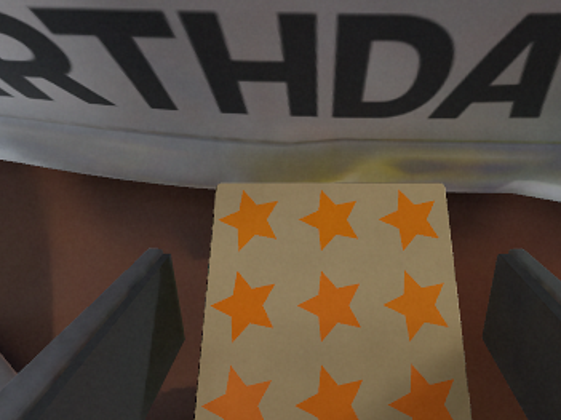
Input: please estimate depth for the small patterned cube at 293,312
Answer in cm.
Output: 7.3 cm
Input: The spot at 237,334 is how far from the camera? Answer in cm.
Output: 7.4 cm
Input: What is the depth value of the spot at 195,110? Answer in cm.
Output: 7.1 cm
Input: Work out how far the spot at 272,347 is from the camera's viewpoint. Answer in cm.
Output: 7.3 cm
Input: The spot at 285,329 is less than 3.9 cm from camera, true? (yes/no)
Output: no
Input: need distance the spot at 195,110 to the small patterned cube at 293,312
Answer in cm.
Output: 4.7 cm
